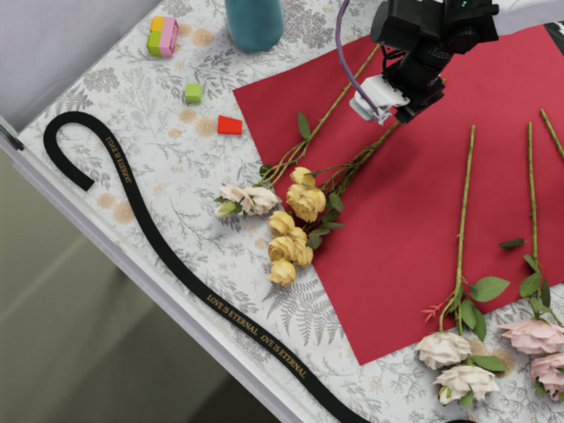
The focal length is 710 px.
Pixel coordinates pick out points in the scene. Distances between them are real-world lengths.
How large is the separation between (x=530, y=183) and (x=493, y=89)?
18.2 centimetres

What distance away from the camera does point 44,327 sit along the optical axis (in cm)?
191.6

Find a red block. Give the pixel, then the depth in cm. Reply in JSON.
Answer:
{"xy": [231, 125], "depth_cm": 121.7}

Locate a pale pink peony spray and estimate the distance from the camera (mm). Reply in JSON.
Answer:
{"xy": [548, 374], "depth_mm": 984}

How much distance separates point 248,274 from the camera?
113.4 cm

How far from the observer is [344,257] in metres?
1.13

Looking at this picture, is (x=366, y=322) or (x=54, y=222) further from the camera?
(x=54, y=222)

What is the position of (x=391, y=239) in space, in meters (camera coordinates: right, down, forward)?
(0.174, 0.045, 1.133)

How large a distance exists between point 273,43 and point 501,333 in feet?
2.05

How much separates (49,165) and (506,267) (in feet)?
2.56

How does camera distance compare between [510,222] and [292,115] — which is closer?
[510,222]

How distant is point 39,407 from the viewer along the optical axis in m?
1.84

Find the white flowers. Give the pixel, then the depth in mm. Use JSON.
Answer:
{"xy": [243, 205], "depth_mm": 1110}

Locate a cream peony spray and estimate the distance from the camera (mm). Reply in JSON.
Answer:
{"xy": [474, 382], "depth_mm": 985}

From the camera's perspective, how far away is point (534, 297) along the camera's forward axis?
1.09 m

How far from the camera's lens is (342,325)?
1091mm

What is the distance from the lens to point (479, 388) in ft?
3.25

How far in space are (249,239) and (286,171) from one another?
132 millimetres

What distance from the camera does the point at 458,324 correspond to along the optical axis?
106.3 centimetres

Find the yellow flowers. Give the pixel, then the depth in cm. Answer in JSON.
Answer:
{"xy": [299, 252], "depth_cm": 108.9}

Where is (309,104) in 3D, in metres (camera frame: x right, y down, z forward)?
(0.048, -0.185, 1.227)

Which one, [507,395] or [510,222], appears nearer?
[507,395]
